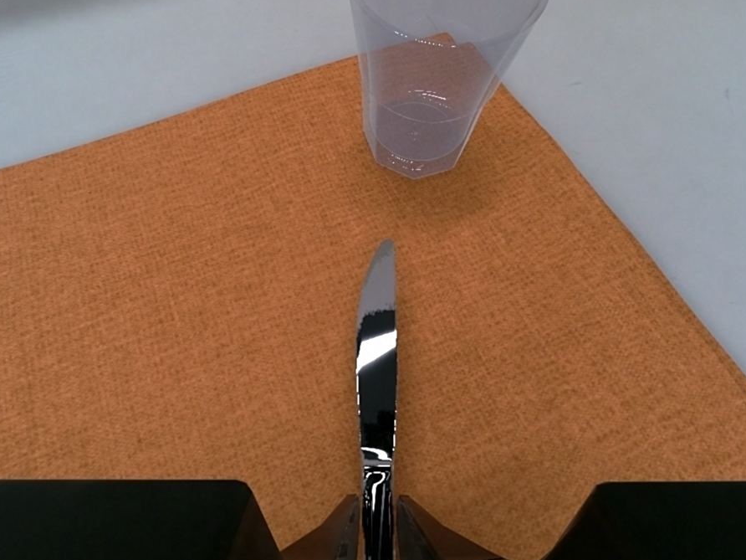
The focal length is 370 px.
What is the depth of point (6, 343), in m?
0.186
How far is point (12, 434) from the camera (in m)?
0.170
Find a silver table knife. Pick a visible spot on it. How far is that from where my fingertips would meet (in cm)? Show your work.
Where the fingertips would meet: pixel (378, 481), depth ≈ 12.0 cm
Silver table knife: pixel (380, 453), depth ≈ 12.9 cm
Ahead = object depth - fingertip depth = 12.9 - 12.0 = 0.9 cm
Right of the fingertips ≈ 0.1 cm
Down from the fingertips ≈ -0.6 cm
Total distance = √(ahead² + right² + down²) = √(0.9² + 0.1² + (-0.6)²) = 1.1 cm
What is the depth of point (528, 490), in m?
0.163
